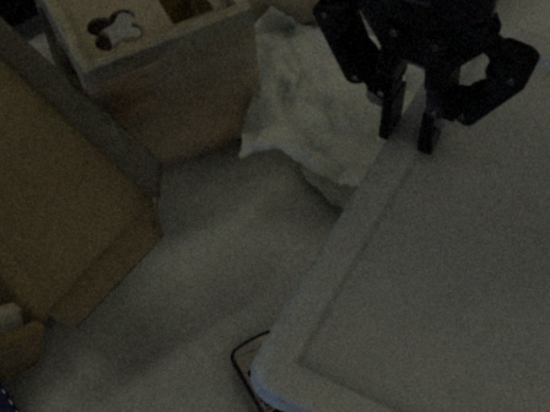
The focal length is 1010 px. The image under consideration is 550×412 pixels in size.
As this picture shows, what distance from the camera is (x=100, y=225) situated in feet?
2.49

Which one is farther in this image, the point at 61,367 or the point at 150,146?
the point at 150,146

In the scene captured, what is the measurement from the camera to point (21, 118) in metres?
0.82

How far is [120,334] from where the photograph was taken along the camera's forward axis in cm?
77.6

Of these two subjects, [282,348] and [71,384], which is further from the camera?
[71,384]

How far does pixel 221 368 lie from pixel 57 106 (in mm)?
247

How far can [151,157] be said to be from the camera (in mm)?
731

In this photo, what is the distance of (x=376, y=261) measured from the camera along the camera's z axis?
60.6cm

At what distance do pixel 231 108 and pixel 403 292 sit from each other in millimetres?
312

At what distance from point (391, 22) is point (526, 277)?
0.17m

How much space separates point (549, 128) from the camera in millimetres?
668

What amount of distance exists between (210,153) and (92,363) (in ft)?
0.71

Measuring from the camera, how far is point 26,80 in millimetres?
830

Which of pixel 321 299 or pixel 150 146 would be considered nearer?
pixel 321 299

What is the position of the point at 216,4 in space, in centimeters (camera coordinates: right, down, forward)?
(-4.6, -15.9, 80.0)

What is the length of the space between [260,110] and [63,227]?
192 mm

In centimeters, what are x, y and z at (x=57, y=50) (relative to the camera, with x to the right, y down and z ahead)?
(-18.2, -13.0, 85.0)

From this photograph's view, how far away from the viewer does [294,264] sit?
2.646 ft

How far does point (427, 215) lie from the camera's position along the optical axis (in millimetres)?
627

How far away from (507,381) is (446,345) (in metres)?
0.04

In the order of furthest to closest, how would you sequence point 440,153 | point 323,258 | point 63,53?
1. point 63,53
2. point 440,153
3. point 323,258

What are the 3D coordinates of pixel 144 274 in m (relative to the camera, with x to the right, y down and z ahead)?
(-0.104, 0.054, 0.808)

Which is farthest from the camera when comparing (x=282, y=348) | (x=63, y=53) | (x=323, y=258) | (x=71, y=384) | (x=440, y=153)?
(x=63, y=53)
